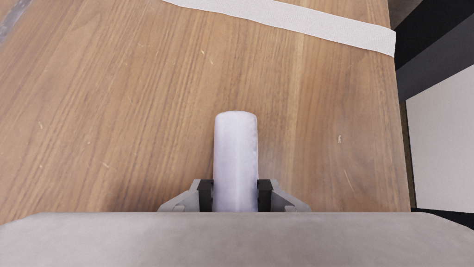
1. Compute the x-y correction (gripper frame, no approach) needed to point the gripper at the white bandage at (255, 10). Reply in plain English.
Move 25 mm right and 168 mm up.
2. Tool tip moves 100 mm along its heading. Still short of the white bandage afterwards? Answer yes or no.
yes
